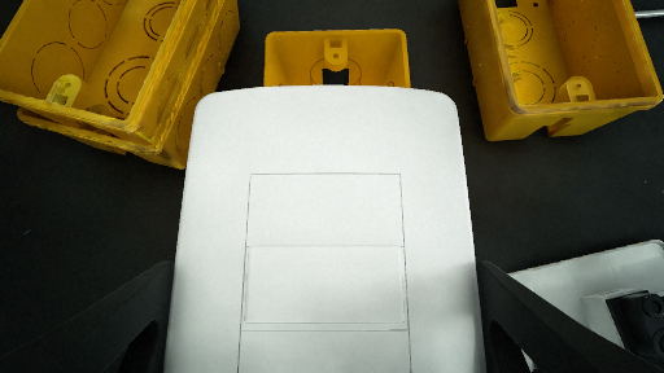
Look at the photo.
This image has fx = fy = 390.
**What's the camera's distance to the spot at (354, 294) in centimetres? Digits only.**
9.7

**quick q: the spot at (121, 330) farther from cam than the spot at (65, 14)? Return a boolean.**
false

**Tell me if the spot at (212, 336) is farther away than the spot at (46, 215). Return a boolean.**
false

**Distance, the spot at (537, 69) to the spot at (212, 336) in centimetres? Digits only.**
22.3

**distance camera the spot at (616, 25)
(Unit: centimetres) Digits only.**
19.0

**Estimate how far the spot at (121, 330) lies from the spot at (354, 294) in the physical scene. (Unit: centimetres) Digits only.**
5.1

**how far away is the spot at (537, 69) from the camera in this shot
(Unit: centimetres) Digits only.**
22.6

